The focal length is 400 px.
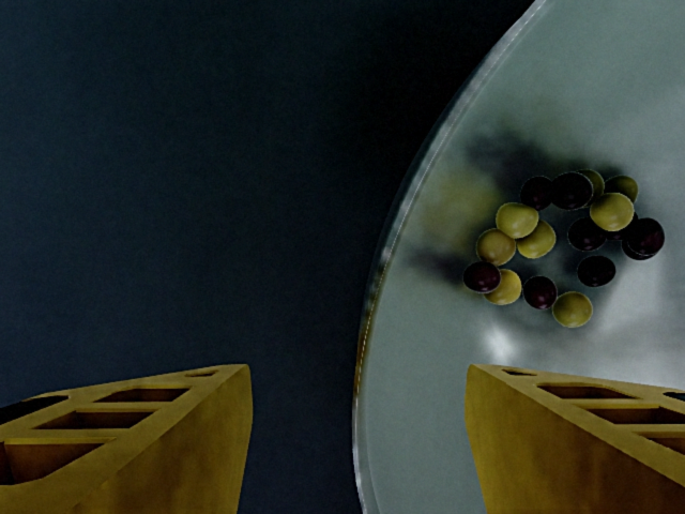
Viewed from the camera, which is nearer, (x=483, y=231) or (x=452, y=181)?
(x=452, y=181)

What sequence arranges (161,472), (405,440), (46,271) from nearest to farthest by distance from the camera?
(161,472), (405,440), (46,271)

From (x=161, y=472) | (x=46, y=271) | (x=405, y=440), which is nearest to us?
(x=161, y=472)

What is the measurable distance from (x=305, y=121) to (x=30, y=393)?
15.4 cm

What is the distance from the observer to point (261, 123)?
145 millimetres

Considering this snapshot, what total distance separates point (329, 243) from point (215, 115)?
6.3 cm

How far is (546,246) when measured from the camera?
0.521 feet

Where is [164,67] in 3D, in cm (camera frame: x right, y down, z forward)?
(-6.0, -6.4, 13.6)

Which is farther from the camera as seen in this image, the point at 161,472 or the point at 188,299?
the point at 188,299

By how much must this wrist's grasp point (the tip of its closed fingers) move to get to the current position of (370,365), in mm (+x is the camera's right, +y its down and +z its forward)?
(4, 3, 25)

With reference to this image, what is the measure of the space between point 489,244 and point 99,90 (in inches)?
5.92

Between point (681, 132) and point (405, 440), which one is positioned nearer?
point (405, 440)

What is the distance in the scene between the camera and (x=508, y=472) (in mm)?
64

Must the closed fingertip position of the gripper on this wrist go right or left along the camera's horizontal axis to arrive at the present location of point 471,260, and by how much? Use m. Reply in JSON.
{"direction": "right", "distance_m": 0.050}

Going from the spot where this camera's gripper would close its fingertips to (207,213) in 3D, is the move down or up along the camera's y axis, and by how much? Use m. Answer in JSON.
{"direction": "up", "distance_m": 0.044}

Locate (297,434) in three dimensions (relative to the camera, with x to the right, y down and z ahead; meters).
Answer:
(-0.021, 0.082, 0.185)

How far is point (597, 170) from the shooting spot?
0.17 m

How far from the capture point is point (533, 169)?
0.16 m

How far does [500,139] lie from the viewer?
0.457 feet

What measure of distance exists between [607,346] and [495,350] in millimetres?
54

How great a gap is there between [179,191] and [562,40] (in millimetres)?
131

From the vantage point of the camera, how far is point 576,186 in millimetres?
147

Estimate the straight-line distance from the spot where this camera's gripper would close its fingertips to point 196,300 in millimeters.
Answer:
96

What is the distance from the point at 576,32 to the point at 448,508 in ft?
0.49

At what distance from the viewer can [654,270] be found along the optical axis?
0.587 ft

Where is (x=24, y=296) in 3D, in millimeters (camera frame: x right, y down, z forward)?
(-120, 15, 151)

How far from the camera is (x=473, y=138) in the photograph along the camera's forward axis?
5.03 inches
